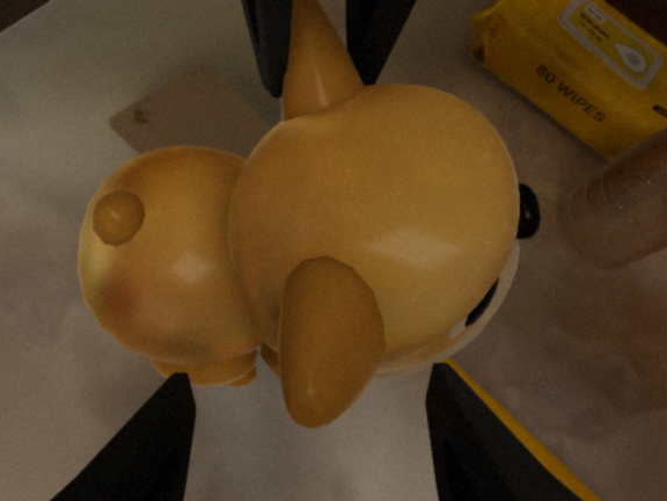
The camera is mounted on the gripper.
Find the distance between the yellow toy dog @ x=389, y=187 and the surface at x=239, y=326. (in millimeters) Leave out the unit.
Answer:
66
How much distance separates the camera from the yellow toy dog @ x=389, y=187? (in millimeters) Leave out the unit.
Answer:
113
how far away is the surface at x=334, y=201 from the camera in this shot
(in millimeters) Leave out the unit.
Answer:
112
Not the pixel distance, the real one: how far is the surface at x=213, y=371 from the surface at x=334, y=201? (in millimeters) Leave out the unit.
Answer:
79
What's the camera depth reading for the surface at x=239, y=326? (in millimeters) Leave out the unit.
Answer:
142
